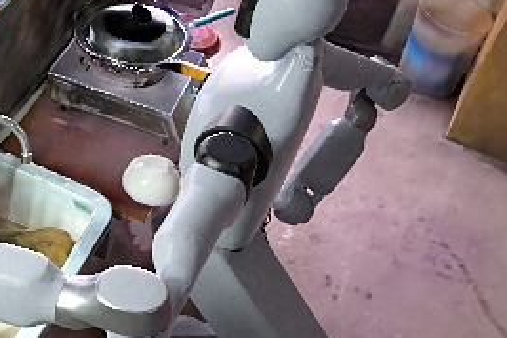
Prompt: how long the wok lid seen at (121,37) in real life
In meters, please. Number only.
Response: 0.26

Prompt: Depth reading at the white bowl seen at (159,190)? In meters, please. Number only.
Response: 2.23

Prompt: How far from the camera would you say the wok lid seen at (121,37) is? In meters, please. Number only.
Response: 2.36

